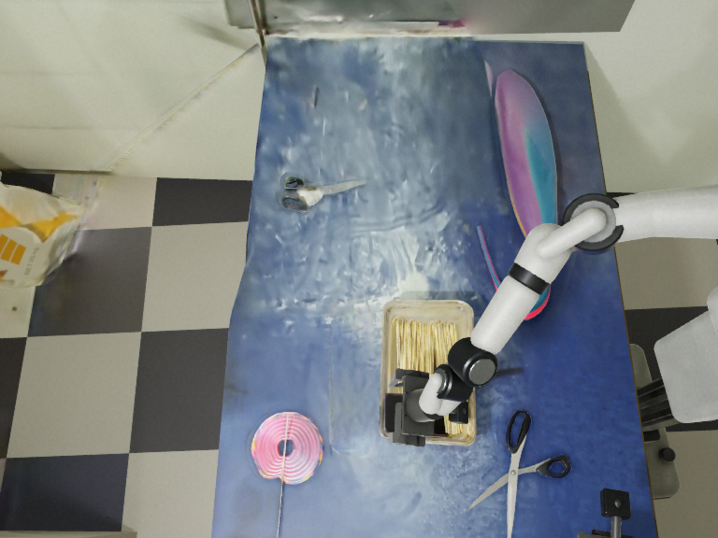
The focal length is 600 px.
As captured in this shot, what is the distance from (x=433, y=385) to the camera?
98.3 cm

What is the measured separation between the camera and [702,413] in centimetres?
107.9

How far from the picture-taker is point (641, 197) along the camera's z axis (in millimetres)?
873

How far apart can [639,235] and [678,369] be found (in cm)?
39.9

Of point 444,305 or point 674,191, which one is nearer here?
point 674,191

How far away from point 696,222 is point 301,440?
0.84 metres

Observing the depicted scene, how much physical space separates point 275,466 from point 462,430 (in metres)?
0.39

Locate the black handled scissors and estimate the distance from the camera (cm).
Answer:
[512, 487], 120.1 cm

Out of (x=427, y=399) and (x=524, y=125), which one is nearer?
(x=427, y=399)

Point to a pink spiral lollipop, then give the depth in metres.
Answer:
(268, 455), 1.247 metres

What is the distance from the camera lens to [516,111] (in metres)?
1.47

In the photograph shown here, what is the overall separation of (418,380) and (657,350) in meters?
0.51

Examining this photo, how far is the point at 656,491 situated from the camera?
1.79 m

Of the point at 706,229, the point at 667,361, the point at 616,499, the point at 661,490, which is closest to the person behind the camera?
the point at 706,229

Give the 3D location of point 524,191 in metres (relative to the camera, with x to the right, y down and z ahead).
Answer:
(0.381, -0.178, 1.383)

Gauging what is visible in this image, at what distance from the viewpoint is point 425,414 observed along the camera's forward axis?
102.4 centimetres

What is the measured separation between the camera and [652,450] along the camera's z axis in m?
1.82

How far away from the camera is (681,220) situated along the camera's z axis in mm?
846

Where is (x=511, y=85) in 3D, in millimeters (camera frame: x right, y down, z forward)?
(384, -462, 1506)
